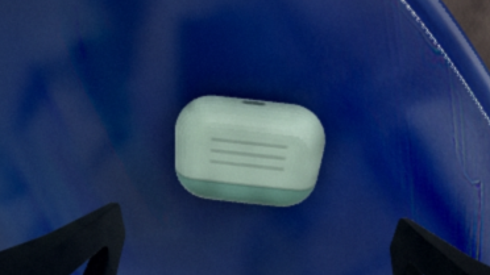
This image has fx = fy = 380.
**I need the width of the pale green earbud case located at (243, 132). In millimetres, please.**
58

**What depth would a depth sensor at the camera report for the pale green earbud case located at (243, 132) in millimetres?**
139

